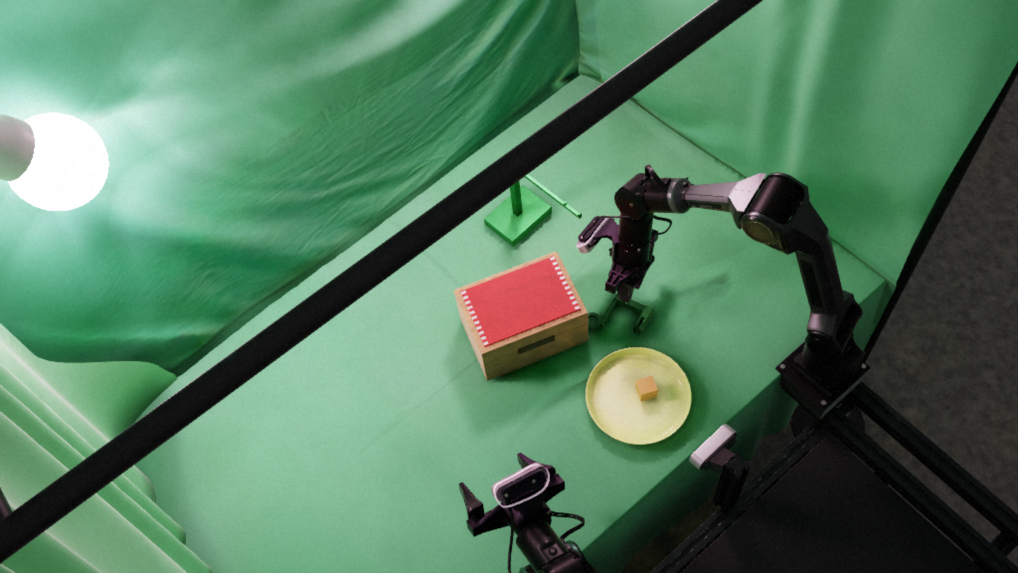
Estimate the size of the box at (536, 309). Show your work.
Real size: about 20.6 cm
Opposite edges: (468, 336), (577, 293)
Size in pixels = sqrt((577 - 468)^2 + (336 - 293)^2) = 117 px
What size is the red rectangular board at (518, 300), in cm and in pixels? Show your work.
Real size: about 18.0 cm
Opposite edges: (472, 319), (567, 282)
Size in pixels = sqrt((567 - 472)^2 + (319 - 282)^2) = 102 px
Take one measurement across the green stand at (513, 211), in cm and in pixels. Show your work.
Real size: about 8.2 cm
Opposite edges: (503, 202), (533, 228)
Size in pixels = sqrt((533 - 503)^2 + (228 - 202)^2) = 40 px
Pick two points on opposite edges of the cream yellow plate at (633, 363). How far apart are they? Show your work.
Real size: about 18.1 cm
Opposite edges: (602, 359), (674, 432)
Size in pixels = sqrt((674 - 602)^2 + (432 - 359)^2) = 103 px
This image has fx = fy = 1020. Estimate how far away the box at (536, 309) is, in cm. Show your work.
Depth = focal length * real size / size in pixels = 1020 * 20.6 / 117 = 179.6 cm
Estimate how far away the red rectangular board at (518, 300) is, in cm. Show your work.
Depth = focal length * real size / size in pixels = 1020 * 18.0 / 102 = 180.0 cm
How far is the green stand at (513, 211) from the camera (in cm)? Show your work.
Depth = focal length * real size / size in pixels = 1020 * 8.2 / 40 = 209.1 cm
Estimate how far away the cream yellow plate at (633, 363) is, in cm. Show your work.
Depth = focal length * real size / size in pixels = 1020 * 18.1 / 103 = 179.2 cm
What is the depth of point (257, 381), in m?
1.877
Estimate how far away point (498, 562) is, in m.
1.679
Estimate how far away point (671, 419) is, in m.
1.780
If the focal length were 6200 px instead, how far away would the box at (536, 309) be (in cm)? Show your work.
Depth = focal length * real size / size in pixels = 6200 * 20.6 / 117 = 1091.6 cm
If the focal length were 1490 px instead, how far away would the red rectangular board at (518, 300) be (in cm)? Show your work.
Depth = focal length * real size / size in pixels = 1490 * 18.0 / 102 = 262.9 cm
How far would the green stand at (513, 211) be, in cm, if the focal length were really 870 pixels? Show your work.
Depth = focal length * real size / size in pixels = 870 * 8.2 / 40 = 178.3 cm
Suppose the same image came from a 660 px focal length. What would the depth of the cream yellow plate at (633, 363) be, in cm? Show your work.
Depth = focal length * real size / size in pixels = 660 * 18.1 / 103 = 116.0 cm
